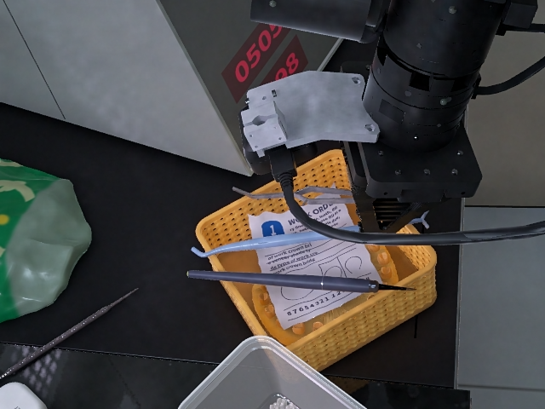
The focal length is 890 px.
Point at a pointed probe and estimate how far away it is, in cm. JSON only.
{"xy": [83, 324], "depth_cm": 65.9}
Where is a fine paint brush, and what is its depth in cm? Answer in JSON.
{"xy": [285, 279], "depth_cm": 58.9}
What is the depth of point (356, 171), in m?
0.51
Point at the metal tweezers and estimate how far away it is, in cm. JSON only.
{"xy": [325, 190], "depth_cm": 63.6}
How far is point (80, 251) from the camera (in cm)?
70.1
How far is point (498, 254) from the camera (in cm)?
153.6
